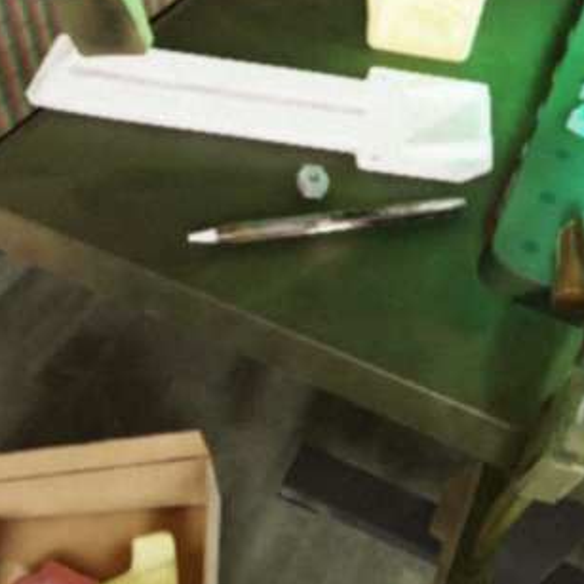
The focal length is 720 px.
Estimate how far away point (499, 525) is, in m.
0.207
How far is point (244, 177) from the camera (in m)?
0.252
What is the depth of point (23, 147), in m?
0.246
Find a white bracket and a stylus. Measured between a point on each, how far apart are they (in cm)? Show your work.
White bracket: at (449, 137), depth ≈ 27.6 cm
Stylus: at (309, 227), depth ≈ 23.5 cm
Offset across the image ≈ 6.1 cm
Depth offset = 27.6 - 23.5 = 4.1 cm
Straight-line distance = sqrt(offset across the image^2 + depth offset^2) = sqrt(6.1^2 + 4.1^2) = 7.3 cm
